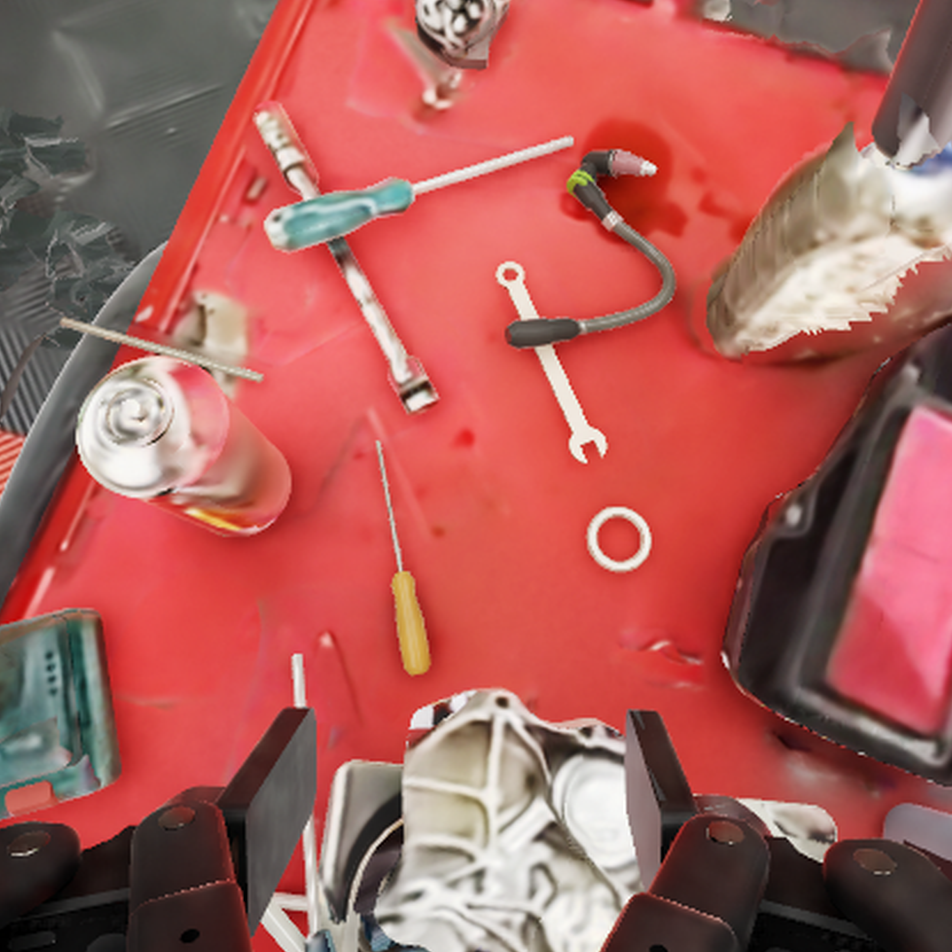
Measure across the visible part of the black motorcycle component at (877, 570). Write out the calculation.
True size ≈ 26.9 cm
Endpoints: (837, 743), (935, 330)
Apparent size = √((935 − 837)² + (743 − 330)²) = 424 px
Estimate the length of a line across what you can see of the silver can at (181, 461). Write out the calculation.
True size ≈ 6.7 cm
Endpoints: (162, 509), (214, 381)
Apparent size = √((214 − 162)² + (509 − 381)²) = 138 px
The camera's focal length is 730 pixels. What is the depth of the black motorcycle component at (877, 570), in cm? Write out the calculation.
Depth = focal length × true size / apparent size = 730 × 26.9 / 424 = 46.3 cm
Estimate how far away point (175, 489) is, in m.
0.32
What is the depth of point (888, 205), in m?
0.34
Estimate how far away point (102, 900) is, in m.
0.10
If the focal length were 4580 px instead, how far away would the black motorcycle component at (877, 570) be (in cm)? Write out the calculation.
Depth = focal length × true size / apparent size = 4580 × 26.9 / 424 = 290.6 cm
